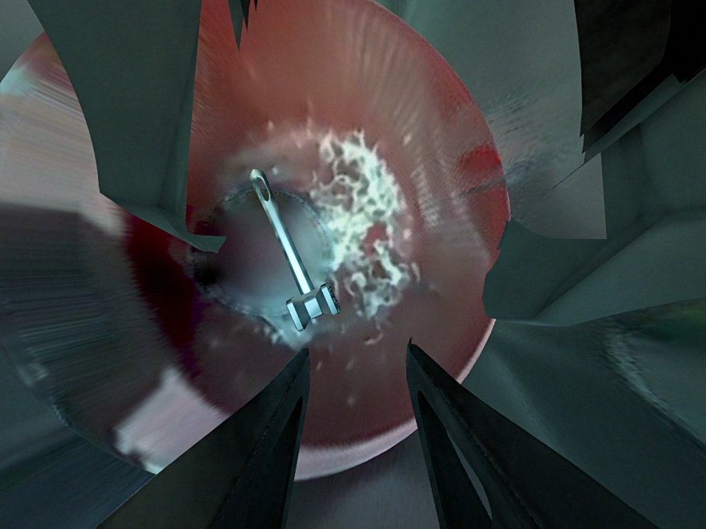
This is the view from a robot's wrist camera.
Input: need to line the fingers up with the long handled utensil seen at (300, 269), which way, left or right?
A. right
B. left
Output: B
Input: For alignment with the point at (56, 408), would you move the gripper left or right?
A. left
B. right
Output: A
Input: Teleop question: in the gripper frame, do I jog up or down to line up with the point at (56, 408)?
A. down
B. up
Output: A
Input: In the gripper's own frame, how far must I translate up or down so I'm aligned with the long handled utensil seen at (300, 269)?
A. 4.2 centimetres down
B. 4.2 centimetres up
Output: A
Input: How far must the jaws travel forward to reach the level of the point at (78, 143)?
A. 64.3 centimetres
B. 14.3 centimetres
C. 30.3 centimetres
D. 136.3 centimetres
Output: B
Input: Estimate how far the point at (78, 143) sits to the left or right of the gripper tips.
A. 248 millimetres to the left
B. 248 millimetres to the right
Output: A
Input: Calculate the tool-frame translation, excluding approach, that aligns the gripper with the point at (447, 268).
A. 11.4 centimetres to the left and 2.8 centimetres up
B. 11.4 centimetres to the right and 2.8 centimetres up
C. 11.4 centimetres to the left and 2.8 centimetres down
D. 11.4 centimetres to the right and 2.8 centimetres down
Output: D
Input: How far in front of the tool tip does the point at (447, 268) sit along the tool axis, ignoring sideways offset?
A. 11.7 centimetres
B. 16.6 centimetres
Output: B
